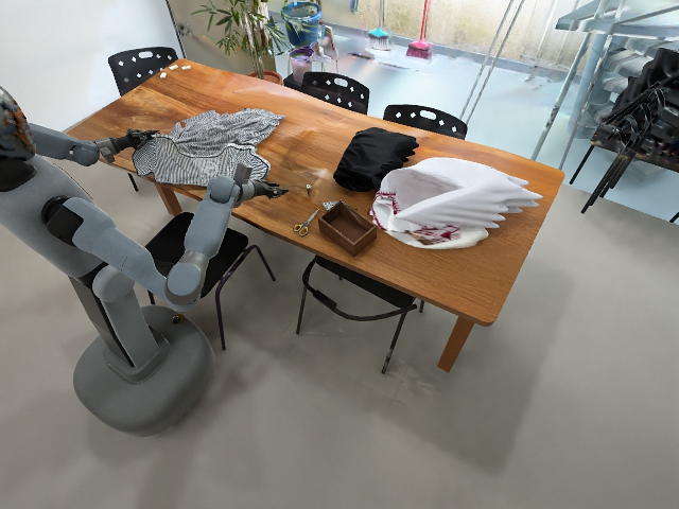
Taking 2 meters as the threshold, is the wooden box at (x=340, y=227) beyond it from the camera? True or false? False
Quick one: depth of the black seat at (x=370, y=284)? I need it in m. About 1.88 meters
please estimate depth for the black garment at (x=383, y=151)
I need it in m. About 1.80 meters
what depth is the chair at (x=226, y=259) at
I need it in m. About 1.99 meters
which is deeper pixel (x=223, y=85) or the white cloth at (x=425, y=206) Pixel (x=223, y=85)
what is distance of pixel (x=149, y=418) to the camera
I need it in m. About 1.75 meters
Tell me the distance from the viewpoint to pixel (x=0, y=464). I need it in m. About 1.87 meters
depth of pixel (x=62, y=248)
I need it in m. About 1.22 meters
